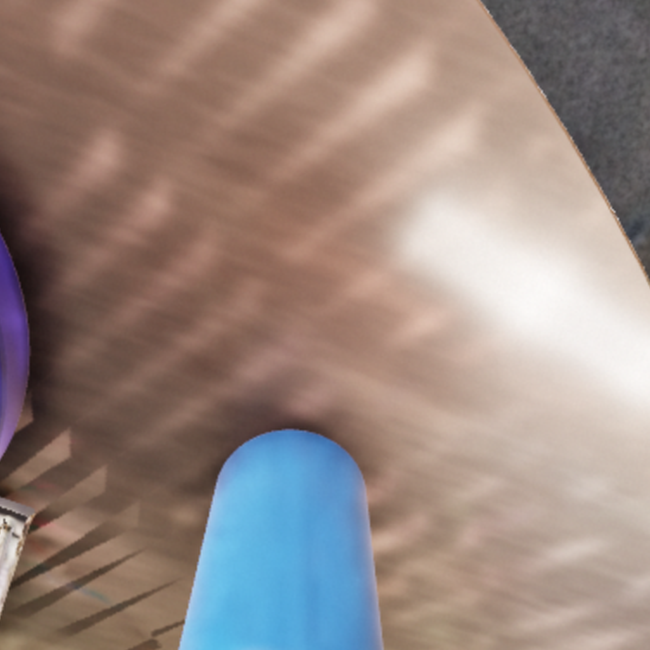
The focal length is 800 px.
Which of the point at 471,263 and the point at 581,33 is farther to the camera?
the point at 581,33

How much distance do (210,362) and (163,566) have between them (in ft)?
0.152

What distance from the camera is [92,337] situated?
0.143m

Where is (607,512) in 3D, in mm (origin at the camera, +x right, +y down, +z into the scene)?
(56, 37, 157)

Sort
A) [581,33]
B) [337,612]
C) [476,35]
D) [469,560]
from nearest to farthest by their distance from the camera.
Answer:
[337,612] < [476,35] < [469,560] < [581,33]

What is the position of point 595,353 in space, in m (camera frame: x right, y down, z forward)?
(0.049, 0.005, 0.145)

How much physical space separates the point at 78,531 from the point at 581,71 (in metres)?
1.160

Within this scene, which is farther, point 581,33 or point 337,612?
point 581,33

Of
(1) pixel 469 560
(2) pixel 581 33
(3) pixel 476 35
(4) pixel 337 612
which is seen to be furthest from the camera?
(2) pixel 581 33

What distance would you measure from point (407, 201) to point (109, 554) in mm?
91

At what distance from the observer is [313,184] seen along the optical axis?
13.5cm

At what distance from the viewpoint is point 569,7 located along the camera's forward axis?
113.2 cm

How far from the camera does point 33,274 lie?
0.139 m

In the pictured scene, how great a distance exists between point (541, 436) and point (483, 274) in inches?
1.37

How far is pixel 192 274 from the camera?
0.458ft

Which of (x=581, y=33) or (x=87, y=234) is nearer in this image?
(x=87, y=234)

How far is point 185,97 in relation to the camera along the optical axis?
5.11 inches

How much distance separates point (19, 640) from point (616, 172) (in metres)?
1.196

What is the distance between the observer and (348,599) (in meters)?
0.107

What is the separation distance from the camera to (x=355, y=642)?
0.100 metres

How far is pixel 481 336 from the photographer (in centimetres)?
14.4

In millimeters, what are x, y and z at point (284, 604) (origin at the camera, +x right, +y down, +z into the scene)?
(-5, 36, 101)
